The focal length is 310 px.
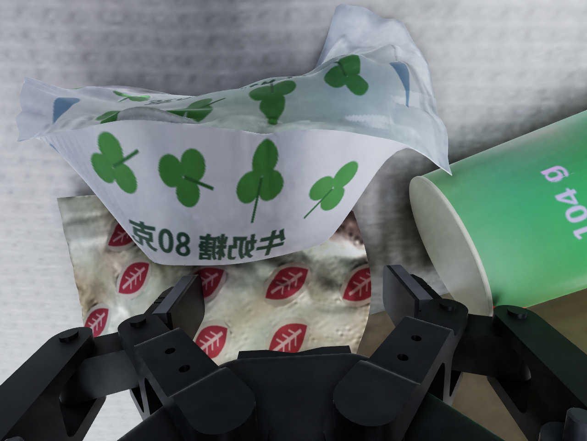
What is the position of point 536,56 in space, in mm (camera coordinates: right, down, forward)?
(108, -73, 138)

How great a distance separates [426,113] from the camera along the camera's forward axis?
0.11 metres

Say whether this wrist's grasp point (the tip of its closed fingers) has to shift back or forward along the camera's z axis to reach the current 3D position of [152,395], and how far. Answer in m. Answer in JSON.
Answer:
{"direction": "back", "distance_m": 0.072}

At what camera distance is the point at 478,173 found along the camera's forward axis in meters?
0.11

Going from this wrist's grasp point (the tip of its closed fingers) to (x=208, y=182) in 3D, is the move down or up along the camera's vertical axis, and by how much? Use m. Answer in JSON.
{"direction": "up", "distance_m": 0.043}

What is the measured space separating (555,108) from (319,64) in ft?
0.37

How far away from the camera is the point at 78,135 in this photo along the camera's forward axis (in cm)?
8.4

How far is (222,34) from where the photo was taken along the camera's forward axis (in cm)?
13.5

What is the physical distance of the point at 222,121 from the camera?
0.272 ft

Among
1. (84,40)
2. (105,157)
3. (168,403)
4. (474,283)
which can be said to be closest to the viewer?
(168,403)

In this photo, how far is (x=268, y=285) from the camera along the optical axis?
5.81 inches

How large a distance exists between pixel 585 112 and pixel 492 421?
12.4cm

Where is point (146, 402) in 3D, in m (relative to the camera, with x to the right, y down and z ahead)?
(-0.039, 0.048, 0.082)

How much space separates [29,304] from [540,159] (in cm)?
26.7

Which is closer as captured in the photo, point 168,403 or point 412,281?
point 168,403

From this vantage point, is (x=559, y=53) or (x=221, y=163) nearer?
(x=221, y=163)

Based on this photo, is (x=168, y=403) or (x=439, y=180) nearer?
(x=168, y=403)

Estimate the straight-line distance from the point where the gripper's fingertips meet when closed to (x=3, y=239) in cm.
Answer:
16.1

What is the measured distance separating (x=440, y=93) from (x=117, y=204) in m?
0.14

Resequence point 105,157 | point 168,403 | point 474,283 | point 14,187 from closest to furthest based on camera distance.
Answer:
1. point 168,403
2. point 105,157
3. point 474,283
4. point 14,187

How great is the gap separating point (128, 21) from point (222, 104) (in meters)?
0.09

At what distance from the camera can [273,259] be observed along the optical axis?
0.480 feet

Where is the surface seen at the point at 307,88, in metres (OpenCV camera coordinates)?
(0.004, -0.039, 0.092)

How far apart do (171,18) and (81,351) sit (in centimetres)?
13.1

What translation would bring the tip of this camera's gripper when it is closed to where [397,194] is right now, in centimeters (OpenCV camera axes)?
(5.4, -4.5, 0.8)

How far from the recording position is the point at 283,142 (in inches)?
3.43

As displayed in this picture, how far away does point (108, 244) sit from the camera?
0.14 m
